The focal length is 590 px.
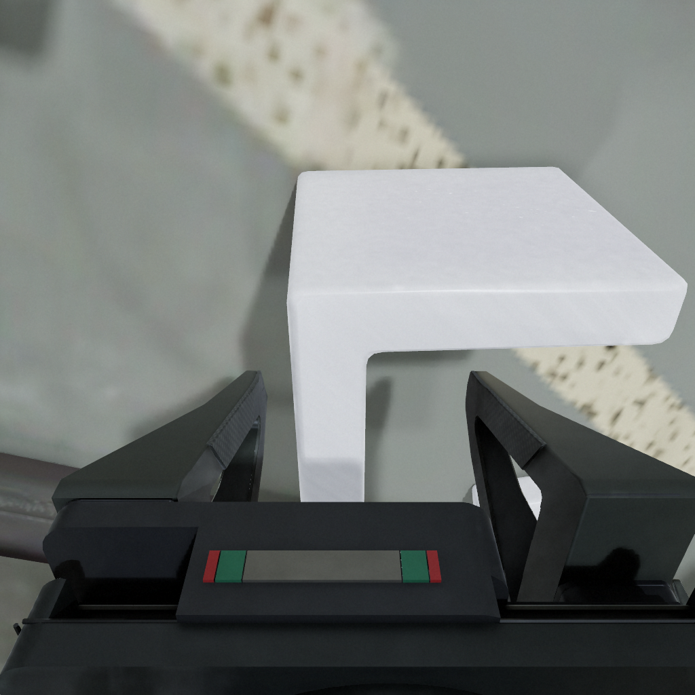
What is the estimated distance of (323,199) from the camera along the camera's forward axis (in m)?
0.176

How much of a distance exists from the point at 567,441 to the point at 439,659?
0.055 meters

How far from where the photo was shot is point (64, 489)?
9.7 centimetres

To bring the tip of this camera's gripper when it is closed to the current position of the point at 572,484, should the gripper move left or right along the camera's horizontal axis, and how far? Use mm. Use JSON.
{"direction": "right", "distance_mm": 33}

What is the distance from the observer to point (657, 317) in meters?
0.136

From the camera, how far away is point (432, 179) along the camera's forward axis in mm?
191

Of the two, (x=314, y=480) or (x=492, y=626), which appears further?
(x=314, y=480)

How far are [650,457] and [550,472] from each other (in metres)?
0.018

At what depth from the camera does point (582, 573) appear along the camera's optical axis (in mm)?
106

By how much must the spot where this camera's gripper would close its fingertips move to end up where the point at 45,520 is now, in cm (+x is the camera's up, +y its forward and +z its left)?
(-5.9, 6.9, 13.0)

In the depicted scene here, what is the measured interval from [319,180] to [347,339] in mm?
76

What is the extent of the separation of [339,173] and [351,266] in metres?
0.070

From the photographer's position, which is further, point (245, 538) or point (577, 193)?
point (577, 193)

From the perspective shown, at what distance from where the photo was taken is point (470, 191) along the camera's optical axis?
0.182m

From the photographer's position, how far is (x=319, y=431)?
151mm

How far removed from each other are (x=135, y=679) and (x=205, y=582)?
14mm

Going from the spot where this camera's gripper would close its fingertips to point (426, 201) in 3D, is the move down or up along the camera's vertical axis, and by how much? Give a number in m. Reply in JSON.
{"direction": "up", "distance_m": 0.055}

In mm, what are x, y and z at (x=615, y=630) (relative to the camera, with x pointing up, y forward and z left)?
(-37, 78, -35)

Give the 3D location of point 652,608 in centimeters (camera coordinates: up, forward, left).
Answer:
(-3.8, 8.7, -4.5)

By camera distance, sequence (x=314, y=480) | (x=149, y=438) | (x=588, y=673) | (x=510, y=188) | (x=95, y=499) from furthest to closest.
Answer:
(x=510, y=188) > (x=314, y=480) > (x=149, y=438) > (x=95, y=499) > (x=588, y=673)

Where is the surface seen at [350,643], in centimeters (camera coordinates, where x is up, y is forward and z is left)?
(-3.8, 7.7, 0.0)

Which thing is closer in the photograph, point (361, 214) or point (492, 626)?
point (492, 626)

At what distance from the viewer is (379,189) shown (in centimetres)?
18.3

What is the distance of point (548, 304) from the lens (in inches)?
5.25

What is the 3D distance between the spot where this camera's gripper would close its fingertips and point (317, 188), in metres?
0.064

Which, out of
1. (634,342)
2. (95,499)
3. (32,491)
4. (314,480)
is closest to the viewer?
(95,499)

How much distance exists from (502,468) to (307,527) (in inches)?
3.19
